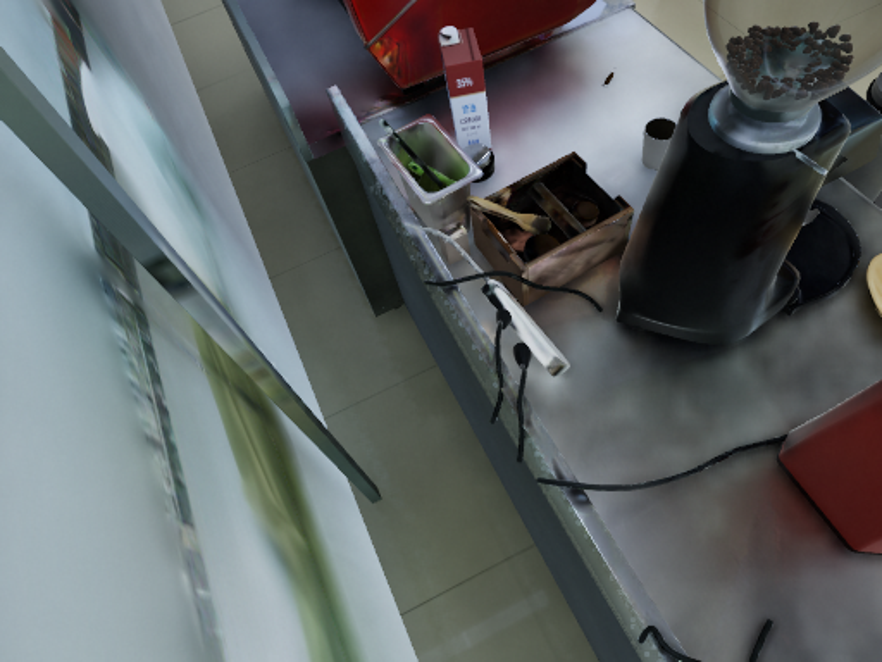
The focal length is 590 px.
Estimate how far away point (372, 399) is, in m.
1.812
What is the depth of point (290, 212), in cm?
224.4
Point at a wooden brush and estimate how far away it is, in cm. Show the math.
Location: (531, 223)
Edges: (467, 204), (549, 228)
Apparent span = sqrt((549 - 467)**2 + (228 - 204)**2) = 85 px
Actual span ~ 13.9 cm
Distance from the camera = focal length * actual span / apparent span = 590 * 13.9 / 85 = 96.5 cm
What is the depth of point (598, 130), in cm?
114.0
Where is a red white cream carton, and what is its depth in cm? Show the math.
Location: (471, 119)
Edges: (447, 94), (485, 87)
Apparent span = sqrt((485 - 447)**2 + (94 - 87)**2) = 39 px
Actual span ~ 6.6 cm
Distance from the camera = focal length * actual span / apparent span = 590 * 6.6 / 39 = 99.8 cm
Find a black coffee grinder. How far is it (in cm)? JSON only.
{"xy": [736, 138], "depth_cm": 61.8}
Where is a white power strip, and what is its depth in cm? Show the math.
Location: (533, 331)
Edges: (480, 289), (554, 376)
Apparent span = sqrt((554 - 480)**2 + (376 - 289)**2) = 114 px
Actual span ~ 17.0 cm
Distance from the camera = focal length * actual span / apparent span = 590 * 17.0 / 114 = 88.0 cm
